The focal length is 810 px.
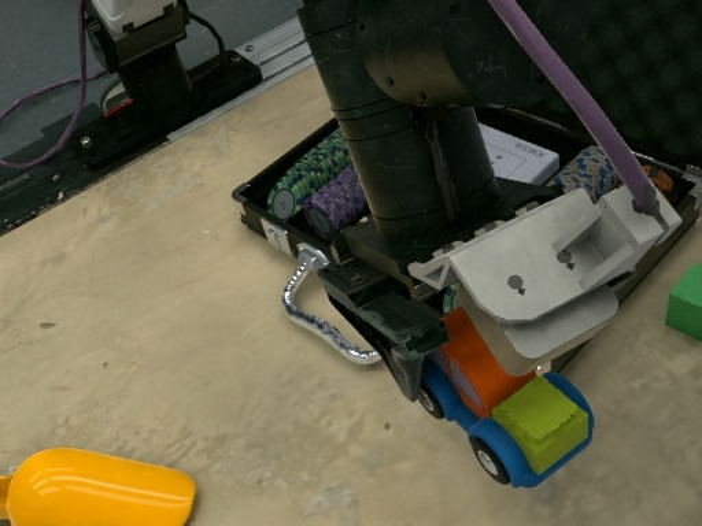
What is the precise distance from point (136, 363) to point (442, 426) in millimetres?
235

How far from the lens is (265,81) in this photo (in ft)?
2.77

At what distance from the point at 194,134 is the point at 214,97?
0.151 ft

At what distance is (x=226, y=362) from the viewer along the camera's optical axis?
583mm

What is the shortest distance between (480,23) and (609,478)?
31.8 centimetres

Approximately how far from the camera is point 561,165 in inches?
24.90

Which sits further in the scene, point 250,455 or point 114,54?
point 114,54

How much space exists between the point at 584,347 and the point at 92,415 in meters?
0.34

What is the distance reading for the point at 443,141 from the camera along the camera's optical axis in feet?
1.07

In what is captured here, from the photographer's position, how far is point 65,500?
1.581 ft

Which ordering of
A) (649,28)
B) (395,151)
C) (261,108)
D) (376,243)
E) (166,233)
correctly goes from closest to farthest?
(395,151) < (376,243) < (649,28) < (166,233) < (261,108)

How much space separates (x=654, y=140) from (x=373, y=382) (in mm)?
273

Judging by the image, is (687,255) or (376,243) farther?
(687,255)

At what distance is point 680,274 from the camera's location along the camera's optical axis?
0.56m

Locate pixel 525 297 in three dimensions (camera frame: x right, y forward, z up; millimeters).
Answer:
(58, 269, -12)

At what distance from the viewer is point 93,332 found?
2.063 feet

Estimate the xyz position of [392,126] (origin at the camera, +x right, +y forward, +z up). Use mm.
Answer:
(17, 324, 55)

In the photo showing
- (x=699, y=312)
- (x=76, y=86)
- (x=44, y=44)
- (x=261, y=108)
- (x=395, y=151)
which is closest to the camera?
(x=395, y=151)

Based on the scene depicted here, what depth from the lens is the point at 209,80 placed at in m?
0.83

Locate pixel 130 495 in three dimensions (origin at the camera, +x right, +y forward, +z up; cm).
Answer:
(-13.4, 49.2, -14.1)

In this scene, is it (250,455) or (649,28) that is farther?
(649,28)

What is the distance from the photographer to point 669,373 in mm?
510

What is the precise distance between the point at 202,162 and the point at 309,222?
0.541 feet
